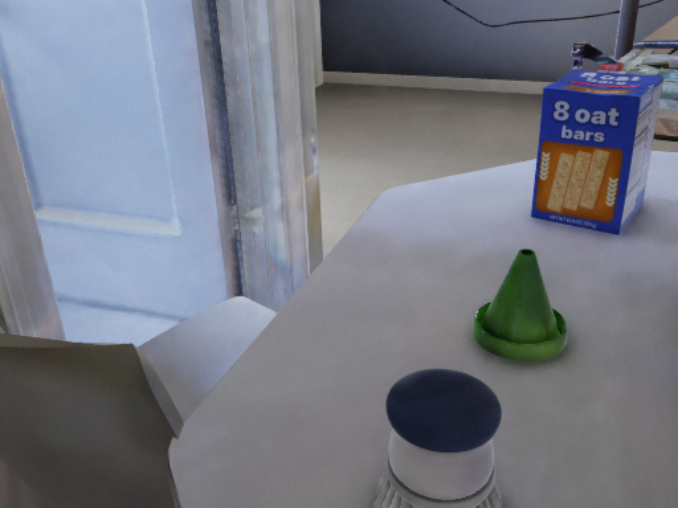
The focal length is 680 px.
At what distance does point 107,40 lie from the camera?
5.310ft

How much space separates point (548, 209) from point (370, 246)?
191 mm

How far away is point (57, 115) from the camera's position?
69.45 inches

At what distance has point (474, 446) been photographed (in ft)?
1.036

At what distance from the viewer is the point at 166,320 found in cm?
193.0

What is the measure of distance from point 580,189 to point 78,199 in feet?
5.024

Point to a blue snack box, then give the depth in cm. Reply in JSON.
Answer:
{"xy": [575, 142], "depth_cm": 65.3}

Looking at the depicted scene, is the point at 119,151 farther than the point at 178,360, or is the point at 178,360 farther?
the point at 119,151

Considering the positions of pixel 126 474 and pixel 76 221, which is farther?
pixel 76 221

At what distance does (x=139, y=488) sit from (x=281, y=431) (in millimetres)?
137

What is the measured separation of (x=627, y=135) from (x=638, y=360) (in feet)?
0.781

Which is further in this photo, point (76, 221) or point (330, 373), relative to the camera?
point (76, 221)

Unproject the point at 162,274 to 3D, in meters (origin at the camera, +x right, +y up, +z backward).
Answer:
(-0.487, -0.057, -1.867)

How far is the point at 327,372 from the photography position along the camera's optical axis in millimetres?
486

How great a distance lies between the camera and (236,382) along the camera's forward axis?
47.9 centimetres

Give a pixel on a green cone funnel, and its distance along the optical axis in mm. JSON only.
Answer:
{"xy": [498, 323], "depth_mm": 496}

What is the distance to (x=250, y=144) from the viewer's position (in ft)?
5.349

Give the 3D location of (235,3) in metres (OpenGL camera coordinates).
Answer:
(-0.229, 0.552, -1.491)

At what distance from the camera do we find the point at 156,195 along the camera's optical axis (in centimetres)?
177.0
